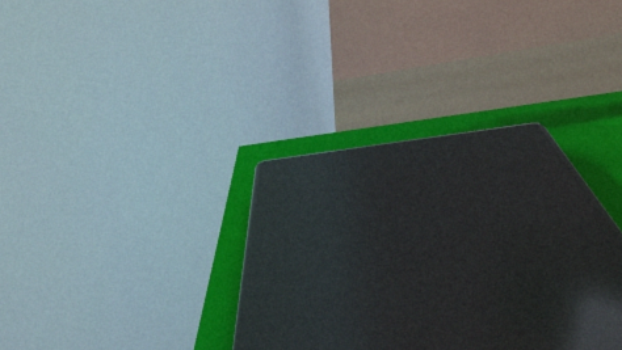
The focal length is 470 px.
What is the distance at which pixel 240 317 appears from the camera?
11.9cm

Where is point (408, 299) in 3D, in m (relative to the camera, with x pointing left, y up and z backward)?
(-0.024, -0.031, -0.117)

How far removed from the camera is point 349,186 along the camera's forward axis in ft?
0.510

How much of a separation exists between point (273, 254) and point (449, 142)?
0.074 m

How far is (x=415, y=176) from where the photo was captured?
0.155 m

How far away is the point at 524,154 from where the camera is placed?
15.6 centimetres

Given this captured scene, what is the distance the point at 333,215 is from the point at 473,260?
0.041 m

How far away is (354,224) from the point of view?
141 millimetres

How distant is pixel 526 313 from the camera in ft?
0.362

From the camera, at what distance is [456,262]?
125 millimetres

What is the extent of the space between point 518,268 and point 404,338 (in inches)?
1.38

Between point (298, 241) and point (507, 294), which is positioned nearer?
point (507, 294)

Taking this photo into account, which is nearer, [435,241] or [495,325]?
[495,325]

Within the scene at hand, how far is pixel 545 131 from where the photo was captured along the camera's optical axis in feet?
0.538

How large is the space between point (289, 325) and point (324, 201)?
4.8 cm

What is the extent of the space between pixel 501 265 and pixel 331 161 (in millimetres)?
67

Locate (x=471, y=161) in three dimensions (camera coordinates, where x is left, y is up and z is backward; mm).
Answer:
(-50, 4, -157)

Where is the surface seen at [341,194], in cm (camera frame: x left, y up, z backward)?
(-1.0, -0.7, -15.3)

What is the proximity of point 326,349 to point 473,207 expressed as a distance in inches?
2.41

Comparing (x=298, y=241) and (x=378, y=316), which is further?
(x=298, y=241)

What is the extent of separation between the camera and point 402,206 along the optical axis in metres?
0.145
